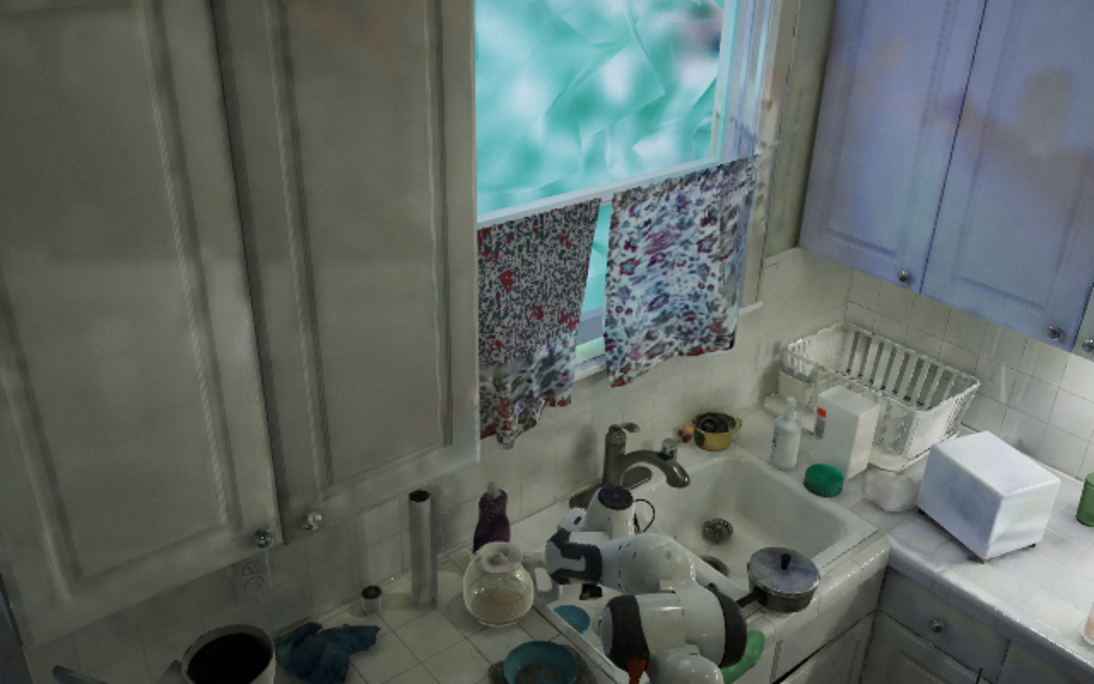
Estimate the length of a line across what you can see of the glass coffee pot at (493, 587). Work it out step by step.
Real size ≈ 17.1 cm
Edges: (485, 544), (524, 616)
Apparent size = √((524 - 485)² + (616 - 544)²) = 82 px
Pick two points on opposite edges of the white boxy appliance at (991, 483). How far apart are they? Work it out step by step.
Real size ≈ 25.9 cm
Edges: (955, 538), (1015, 449)
Apparent size = √((1015 - 955)² + (538 - 449)²) = 107 px
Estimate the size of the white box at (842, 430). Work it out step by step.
Real size ≈ 20.5 cm
Edges: (834, 466), (851, 391)
Apparent size = √((851 - 834)² + (466 - 391)²) = 77 px
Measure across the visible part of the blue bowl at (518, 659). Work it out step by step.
Real size ≈ 14.1 cm
Edges: (504, 661), (576, 661)
Apparent size = 576 - 504 = 72 px
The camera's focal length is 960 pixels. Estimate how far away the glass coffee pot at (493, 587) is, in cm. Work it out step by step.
Depth = focal length × real size / apparent size = 960 × 17.1 / 82 = 200.2 cm
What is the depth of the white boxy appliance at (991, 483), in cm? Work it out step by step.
Depth = focal length × real size / apparent size = 960 × 25.9 / 107 = 232.4 cm
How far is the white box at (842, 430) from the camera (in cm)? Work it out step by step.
Depth = focal length × real size / apparent size = 960 × 20.5 / 77 = 255.6 cm
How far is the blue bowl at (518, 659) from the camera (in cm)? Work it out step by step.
Depth = focal length × real size / apparent size = 960 × 14.1 / 72 = 188.0 cm
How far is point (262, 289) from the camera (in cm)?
133.1
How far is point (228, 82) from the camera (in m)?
1.195
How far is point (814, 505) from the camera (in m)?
2.454
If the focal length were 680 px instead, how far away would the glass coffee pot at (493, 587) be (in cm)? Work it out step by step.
Depth = focal length × real size / apparent size = 680 × 17.1 / 82 = 141.8 cm
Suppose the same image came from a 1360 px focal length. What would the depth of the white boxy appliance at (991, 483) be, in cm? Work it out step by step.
Depth = focal length × real size / apparent size = 1360 × 25.9 / 107 = 329.2 cm
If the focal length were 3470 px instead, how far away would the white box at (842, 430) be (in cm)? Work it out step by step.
Depth = focal length × real size / apparent size = 3470 × 20.5 / 77 = 923.8 cm
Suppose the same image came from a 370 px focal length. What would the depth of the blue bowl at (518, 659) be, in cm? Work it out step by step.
Depth = focal length × real size / apparent size = 370 × 14.1 / 72 = 72.5 cm
